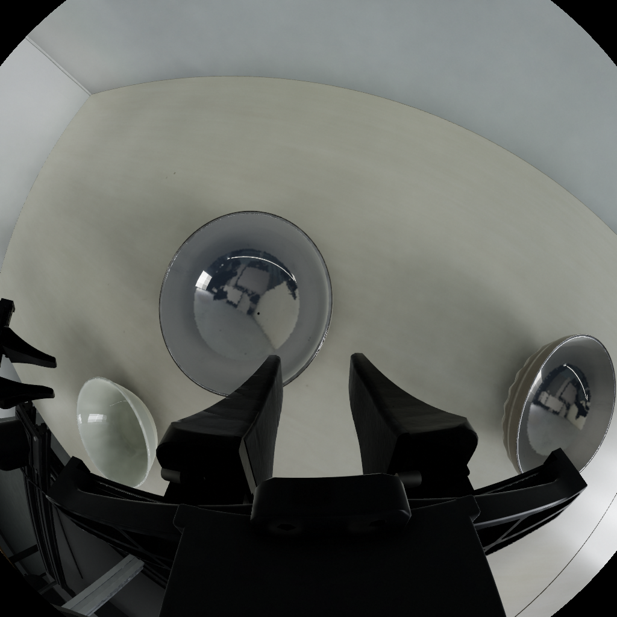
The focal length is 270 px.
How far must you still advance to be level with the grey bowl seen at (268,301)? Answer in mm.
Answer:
The grey bowl seen at (268,301) is 127 mm ahead.
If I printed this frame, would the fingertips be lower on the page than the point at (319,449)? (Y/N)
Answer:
N.
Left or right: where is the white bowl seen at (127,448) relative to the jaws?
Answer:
Should be left.
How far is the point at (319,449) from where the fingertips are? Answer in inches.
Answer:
6.1 in in a straight line.
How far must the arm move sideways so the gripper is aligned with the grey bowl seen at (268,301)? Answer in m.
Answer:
That's 0.041 m to the left.
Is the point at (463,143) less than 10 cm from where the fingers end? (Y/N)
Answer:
N
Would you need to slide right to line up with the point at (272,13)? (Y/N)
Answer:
N
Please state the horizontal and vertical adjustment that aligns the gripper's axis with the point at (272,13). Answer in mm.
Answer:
To line the gripper up with the point at (272,13) in its own frame, it should move 47 mm to the left and 332 mm up.
